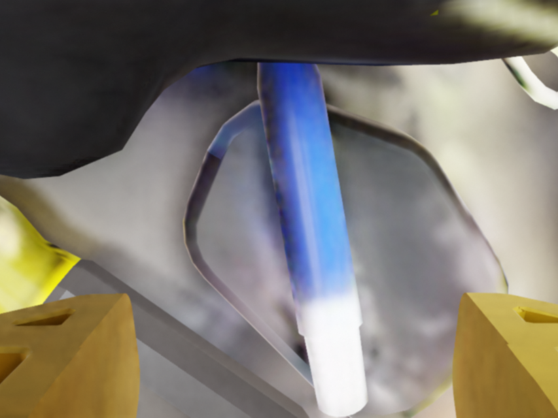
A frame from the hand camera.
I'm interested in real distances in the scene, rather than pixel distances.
**Question:** How far is it from the spot at (87, 408) over to the spot at (409, 80)? A rough figure will do.
**Answer:** 10 cm

**Question:** Of the spot at (541, 205) and the spot at (87, 408), which lies nearer to the camera?
**Answer:** The spot at (87, 408)

**Question:** Tell me the distance from the viewpoint to the spot at (409, 80). A rough figure will do.
**Answer:** 15 cm

**Question:** Are the camera and the spot at (171, 128) less than 8 cm apart? Write 1 for yes and 0 for no.
**Answer:** 0

**Question:** please estimate depth for the spot at (53, 283)
A rough figure will do.
**Answer:** 14 cm

**Question:** Tell me the distance from the viewpoint to the spot at (171, 123). A rough figure will do.
**Answer:** 15 cm

**Question:** What's the camera depth reading for the spot at (29, 93)? A rough figure will do.
**Answer:** 10 cm

**Question:** How far apart are the spot at (541, 205) and the spot at (171, 123) in real space, point to point? A rough figure will do.
**Answer:** 8 cm

